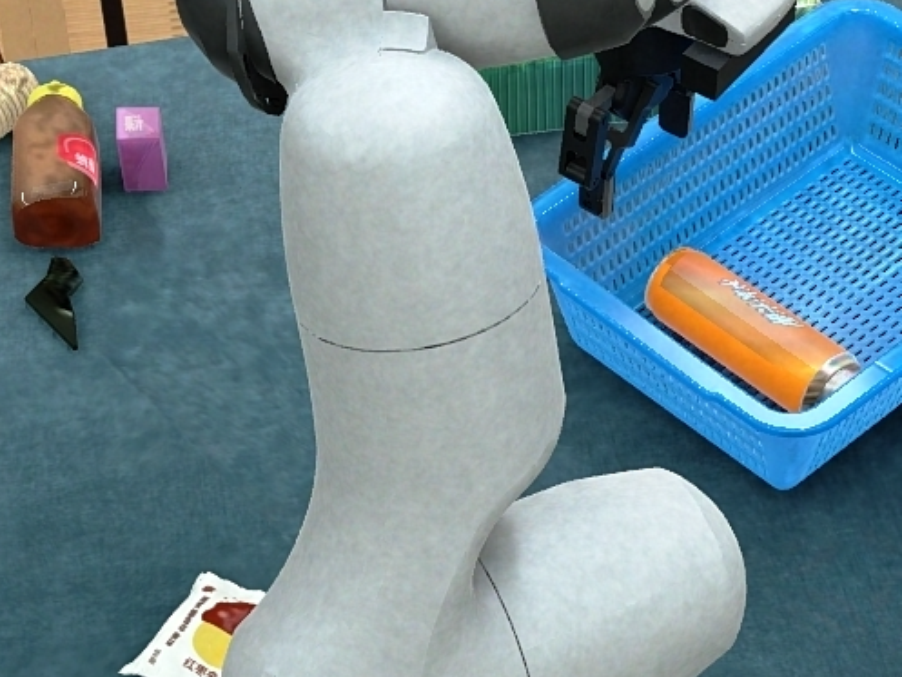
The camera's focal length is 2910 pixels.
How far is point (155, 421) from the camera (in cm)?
194.9
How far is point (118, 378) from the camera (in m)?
1.979
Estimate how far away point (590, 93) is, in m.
2.096
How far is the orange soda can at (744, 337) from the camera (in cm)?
190.4
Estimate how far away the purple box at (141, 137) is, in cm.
213.9
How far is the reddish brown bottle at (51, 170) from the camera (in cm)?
207.4
